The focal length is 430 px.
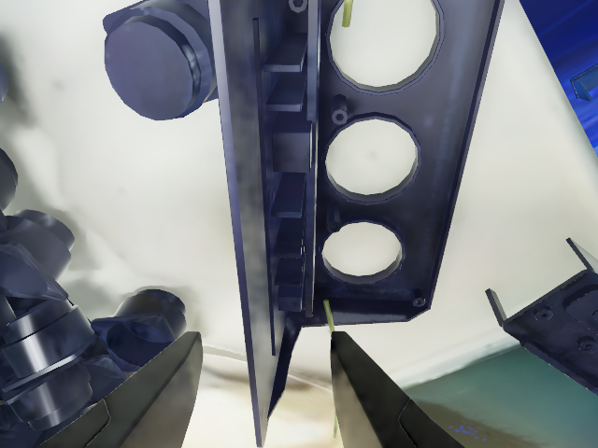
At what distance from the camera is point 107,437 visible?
76mm

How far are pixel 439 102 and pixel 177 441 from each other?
152 millimetres

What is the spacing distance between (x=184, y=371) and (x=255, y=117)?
7.0 centimetres

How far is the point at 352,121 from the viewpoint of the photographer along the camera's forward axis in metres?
0.178

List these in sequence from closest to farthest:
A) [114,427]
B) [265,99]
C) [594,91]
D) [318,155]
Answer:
[114,427]
[265,99]
[318,155]
[594,91]

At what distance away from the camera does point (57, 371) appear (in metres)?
0.231

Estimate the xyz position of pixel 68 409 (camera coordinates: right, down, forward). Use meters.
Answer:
(-0.129, 0.104, 0.239)

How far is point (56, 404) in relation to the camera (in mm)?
231

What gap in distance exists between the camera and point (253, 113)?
0.117m

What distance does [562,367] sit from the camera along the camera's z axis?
216 millimetres

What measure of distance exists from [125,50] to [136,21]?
0.011 m

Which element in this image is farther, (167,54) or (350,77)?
(350,77)

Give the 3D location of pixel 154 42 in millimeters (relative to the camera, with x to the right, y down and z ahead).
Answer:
(-48, -61, 143)

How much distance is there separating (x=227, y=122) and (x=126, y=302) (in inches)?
6.93

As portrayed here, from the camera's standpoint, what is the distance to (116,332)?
0.804 ft

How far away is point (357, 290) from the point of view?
0.776ft

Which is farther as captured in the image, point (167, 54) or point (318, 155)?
point (318, 155)
